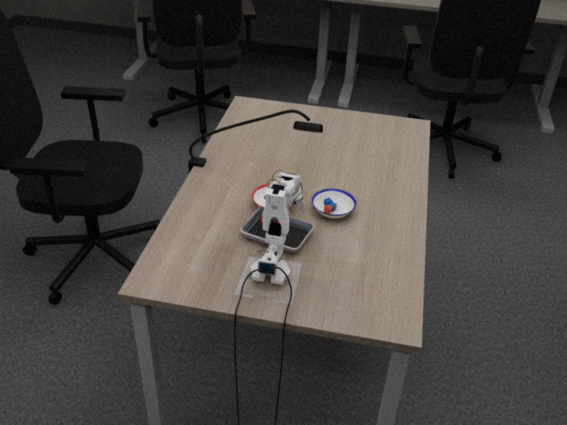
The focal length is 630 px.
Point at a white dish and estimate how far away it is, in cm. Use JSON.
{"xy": [338, 196], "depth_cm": 203.4}
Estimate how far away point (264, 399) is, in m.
2.31
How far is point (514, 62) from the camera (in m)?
3.18
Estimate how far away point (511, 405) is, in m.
2.32
